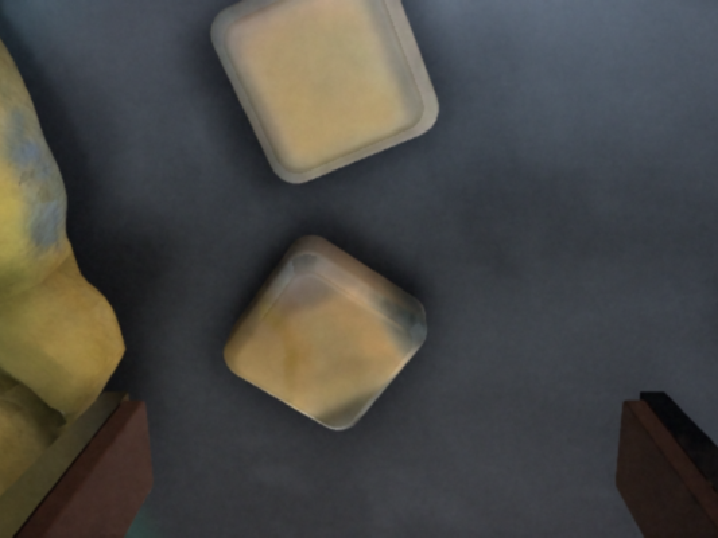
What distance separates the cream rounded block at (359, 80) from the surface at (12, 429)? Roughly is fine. 9 centimeters.
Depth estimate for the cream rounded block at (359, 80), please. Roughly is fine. 13 centimeters.
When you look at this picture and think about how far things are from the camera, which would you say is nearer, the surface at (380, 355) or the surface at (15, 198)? The surface at (15, 198).
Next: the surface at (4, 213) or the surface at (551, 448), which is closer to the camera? The surface at (4, 213).
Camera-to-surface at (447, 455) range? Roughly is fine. 17 centimeters.
